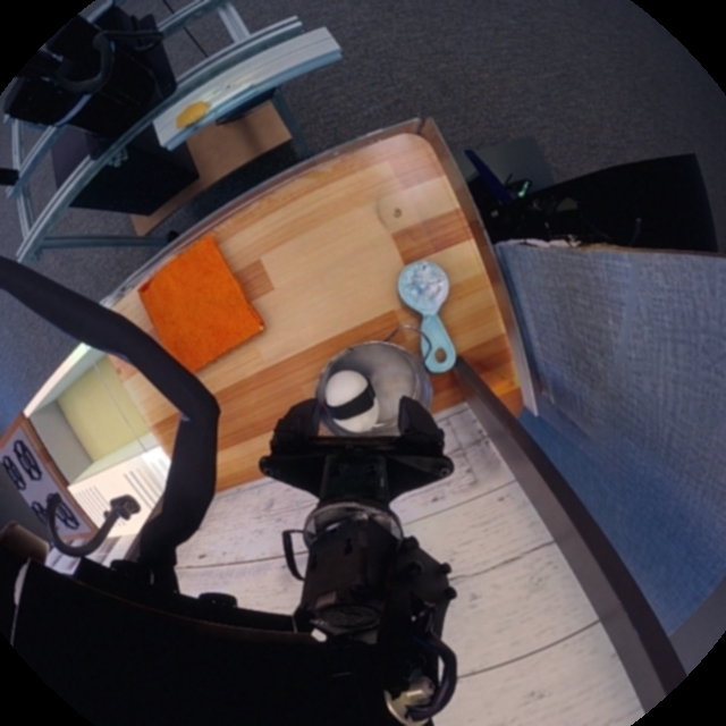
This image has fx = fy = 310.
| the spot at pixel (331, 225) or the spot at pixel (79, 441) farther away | the spot at pixel (79, 441) |
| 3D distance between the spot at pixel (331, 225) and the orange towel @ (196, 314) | 14.2 cm |
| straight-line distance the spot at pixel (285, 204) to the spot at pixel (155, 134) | 43.4 cm |
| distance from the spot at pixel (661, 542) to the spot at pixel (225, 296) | 42.9 cm |
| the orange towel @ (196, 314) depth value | 24.8 cm |
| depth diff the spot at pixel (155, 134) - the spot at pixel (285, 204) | 13.2 cm |
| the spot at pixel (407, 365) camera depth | 26.9 cm |
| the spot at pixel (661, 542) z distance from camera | 13.7 cm |
